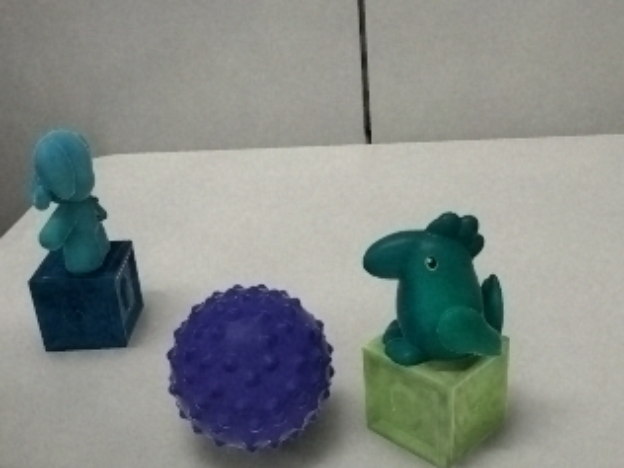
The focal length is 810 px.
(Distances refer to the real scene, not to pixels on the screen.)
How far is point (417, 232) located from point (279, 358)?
89 millimetres

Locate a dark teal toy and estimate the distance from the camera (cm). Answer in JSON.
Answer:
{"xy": [437, 311], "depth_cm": 37.5}

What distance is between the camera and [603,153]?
30.85 inches

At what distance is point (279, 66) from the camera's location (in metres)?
0.835

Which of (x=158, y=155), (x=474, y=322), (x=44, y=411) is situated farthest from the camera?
(x=158, y=155)

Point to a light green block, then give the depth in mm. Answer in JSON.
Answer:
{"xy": [467, 413], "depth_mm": 401}

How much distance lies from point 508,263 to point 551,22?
0.314 m

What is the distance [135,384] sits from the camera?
489 millimetres

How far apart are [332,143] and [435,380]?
0.515 metres

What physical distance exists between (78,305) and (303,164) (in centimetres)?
35.2

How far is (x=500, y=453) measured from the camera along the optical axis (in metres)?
0.408

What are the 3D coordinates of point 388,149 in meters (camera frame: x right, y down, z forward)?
(0.079, -0.087, 0.841)

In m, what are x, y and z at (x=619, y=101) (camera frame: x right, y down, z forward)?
(0.309, -0.133, 0.818)

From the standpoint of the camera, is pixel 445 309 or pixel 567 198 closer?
pixel 445 309

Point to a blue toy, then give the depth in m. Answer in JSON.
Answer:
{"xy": [79, 220], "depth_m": 0.501}

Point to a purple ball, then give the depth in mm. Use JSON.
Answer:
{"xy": [237, 352], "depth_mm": 383}

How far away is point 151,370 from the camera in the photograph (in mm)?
501

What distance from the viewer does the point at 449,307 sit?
373 millimetres

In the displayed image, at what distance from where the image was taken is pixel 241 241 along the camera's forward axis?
0.662m

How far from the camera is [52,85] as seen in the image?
86.8 cm

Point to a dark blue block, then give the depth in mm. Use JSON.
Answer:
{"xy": [70, 316], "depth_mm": 517}

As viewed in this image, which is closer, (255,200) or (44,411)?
(44,411)
